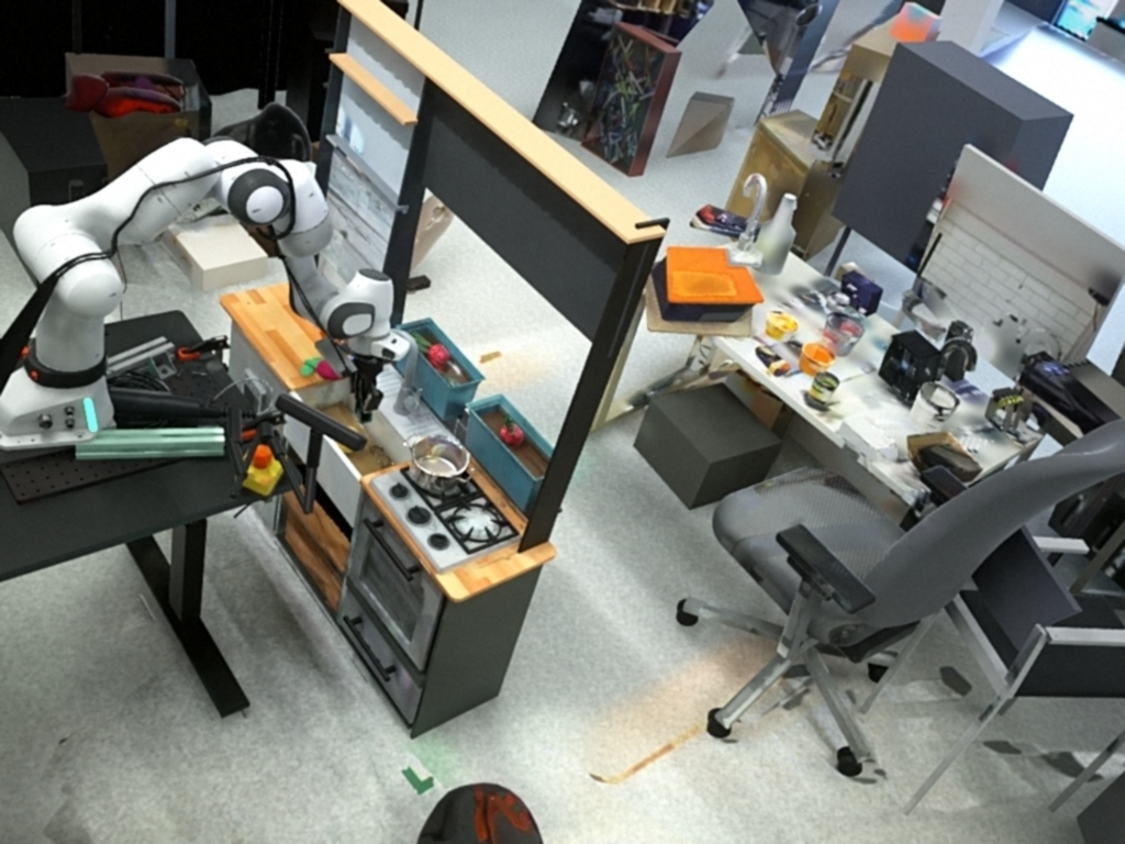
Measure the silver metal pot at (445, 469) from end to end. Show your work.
Physical size ≈ 13.1 cm
Edge pixels: (409, 470), (464, 448)
Size in pixels = √((464 - 409)² + (470 - 448)²) = 59 px
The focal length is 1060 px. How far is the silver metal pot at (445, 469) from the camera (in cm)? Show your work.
Distance from the camera = focal length · physical size / size in pixels = 1060 · 13.1 / 59 = 235.4 cm
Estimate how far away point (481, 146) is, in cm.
215.6
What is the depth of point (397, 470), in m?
2.386
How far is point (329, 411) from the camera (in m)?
2.638
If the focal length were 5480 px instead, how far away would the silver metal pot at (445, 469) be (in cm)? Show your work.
Distance from the camera = focal length · physical size / size in pixels = 5480 · 13.1 / 59 = 1216.7 cm
